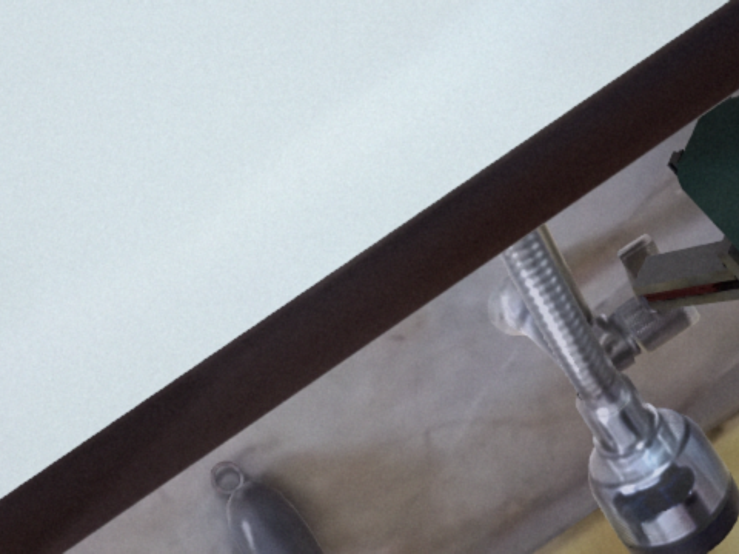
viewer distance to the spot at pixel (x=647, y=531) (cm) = 80.0
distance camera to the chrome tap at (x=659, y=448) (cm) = 79.4
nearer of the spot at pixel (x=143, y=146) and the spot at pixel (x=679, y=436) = spot at pixel (x=143, y=146)
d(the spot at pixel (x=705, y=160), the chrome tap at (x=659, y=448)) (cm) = 11.1
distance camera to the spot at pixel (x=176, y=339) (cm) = 48.7
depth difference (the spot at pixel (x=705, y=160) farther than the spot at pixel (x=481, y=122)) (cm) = 28.9
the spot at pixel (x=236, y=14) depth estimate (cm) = 43.9
